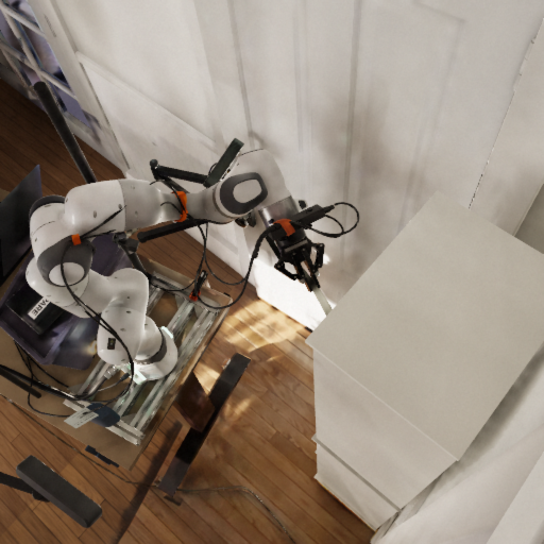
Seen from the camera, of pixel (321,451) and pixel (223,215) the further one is pixel (321,451).
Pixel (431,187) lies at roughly 4.5ft from the camera.
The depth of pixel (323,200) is 5.7ft.
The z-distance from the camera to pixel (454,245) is 3.4ft.
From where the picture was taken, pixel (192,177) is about 5.8ft away.
